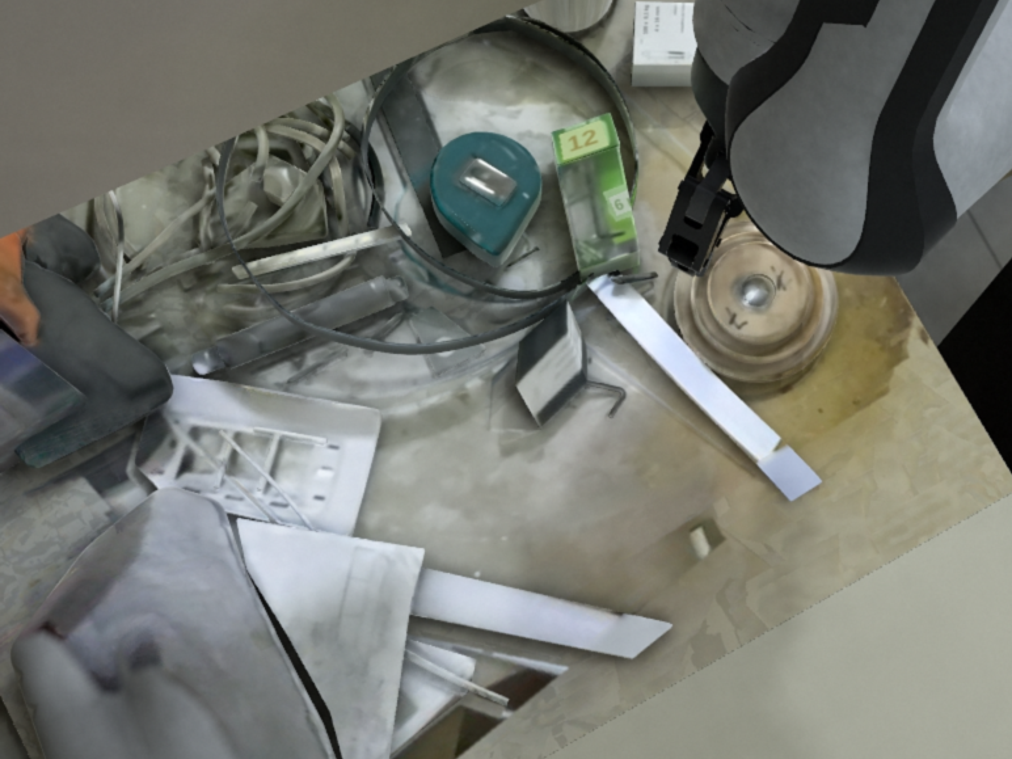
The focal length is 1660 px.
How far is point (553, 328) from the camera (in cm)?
93.9
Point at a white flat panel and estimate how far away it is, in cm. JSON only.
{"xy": [351, 635], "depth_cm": 90.6}
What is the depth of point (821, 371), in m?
0.970
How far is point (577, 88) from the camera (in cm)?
99.9
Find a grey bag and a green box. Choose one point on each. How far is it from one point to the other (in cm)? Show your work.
Grey bag: pixel (224, 711), depth ≈ 87.4 cm
Green box: pixel (602, 167), depth ≈ 94.8 cm
Gap across the image ≈ 35.7 cm
Depth gap = 94.8 - 87.4 = 7.4 cm
Straight-line distance = √(gap across the image² + depth gap²) = √(35.7² + 7.4²) = 36.5 cm
